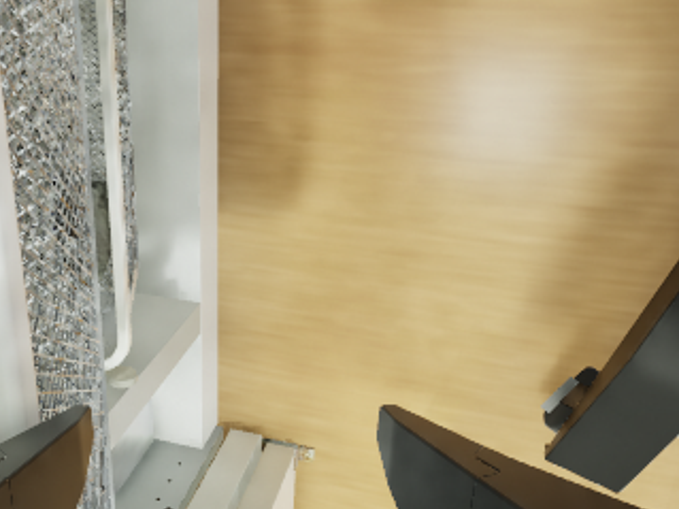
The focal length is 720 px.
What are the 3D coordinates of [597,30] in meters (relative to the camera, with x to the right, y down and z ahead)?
(0.216, -0.192, 0.672)

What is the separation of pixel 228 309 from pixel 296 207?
0.155 meters

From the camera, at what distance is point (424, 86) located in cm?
71.2

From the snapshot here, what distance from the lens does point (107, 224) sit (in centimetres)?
63.0

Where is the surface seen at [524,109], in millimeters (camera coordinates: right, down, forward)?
(165, -132, 705)

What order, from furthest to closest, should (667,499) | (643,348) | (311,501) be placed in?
1. (311,501)
2. (667,499)
3. (643,348)

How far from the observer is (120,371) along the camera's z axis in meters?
0.620

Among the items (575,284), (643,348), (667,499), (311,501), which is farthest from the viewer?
(311,501)

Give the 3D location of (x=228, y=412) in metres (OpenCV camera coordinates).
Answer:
(-0.140, 0.198, 0.891)

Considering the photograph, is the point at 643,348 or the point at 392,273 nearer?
the point at 643,348

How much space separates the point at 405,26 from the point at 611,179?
236 millimetres

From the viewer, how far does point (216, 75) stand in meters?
0.734

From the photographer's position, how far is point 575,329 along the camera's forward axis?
773mm

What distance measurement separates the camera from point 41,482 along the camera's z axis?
0.131 metres

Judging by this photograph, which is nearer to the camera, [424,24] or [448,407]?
[424,24]

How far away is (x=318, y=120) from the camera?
740mm

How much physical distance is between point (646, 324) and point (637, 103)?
19.8 centimetres

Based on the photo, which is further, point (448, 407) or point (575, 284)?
point (448, 407)

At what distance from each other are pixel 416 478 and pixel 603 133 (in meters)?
0.608

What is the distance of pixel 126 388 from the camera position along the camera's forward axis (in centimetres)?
60.9

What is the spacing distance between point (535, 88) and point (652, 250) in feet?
0.619

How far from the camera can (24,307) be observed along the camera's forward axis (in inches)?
5.47

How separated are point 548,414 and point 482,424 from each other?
76 mm
